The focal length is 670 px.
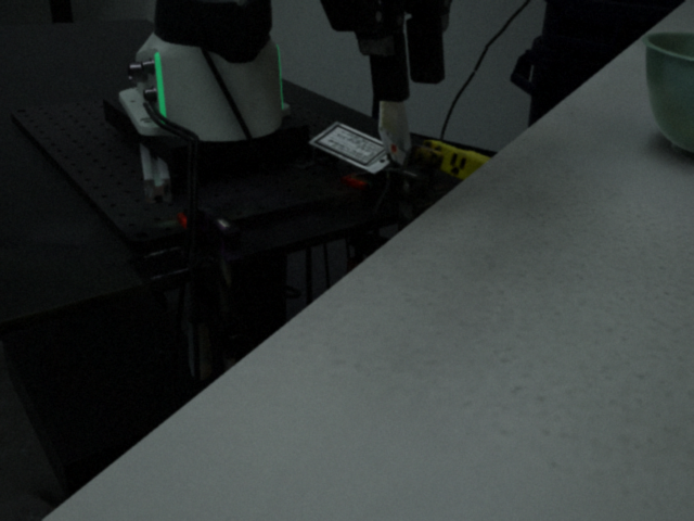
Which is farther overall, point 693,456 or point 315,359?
point 315,359

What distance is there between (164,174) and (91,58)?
0.721 meters

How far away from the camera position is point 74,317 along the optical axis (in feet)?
5.330

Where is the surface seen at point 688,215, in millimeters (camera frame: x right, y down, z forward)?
(238, -31, 467)

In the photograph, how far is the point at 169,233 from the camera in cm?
62.0

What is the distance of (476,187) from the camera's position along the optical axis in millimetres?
491

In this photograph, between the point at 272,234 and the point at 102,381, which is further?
the point at 102,381

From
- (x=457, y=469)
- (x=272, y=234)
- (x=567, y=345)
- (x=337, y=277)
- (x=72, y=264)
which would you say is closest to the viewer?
(x=457, y=469)

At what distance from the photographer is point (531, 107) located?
2134 millimetres

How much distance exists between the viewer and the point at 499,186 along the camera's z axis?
1.625ft

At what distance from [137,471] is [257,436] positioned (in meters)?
0.045

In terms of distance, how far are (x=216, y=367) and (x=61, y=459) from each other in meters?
0.592

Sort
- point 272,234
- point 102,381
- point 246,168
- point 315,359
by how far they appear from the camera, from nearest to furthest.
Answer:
1. point 315,359
2. point 272,234
3. point 246,168
4. point 102,381

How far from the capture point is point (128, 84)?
112.0 centimetres

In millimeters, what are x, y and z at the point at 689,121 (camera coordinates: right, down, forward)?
(274, -111, 536)

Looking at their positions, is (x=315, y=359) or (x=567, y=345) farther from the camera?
(x=567, y=345)

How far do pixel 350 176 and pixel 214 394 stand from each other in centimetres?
50.6

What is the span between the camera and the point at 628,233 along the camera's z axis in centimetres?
43.5

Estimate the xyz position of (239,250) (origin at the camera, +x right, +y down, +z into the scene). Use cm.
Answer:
(-9.3, -0.9, 57.5)

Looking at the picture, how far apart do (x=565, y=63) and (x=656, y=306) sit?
1.705 metres

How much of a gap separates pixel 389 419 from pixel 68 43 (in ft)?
4.379

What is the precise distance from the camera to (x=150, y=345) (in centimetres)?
154.3

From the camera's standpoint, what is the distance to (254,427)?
0.261 meters
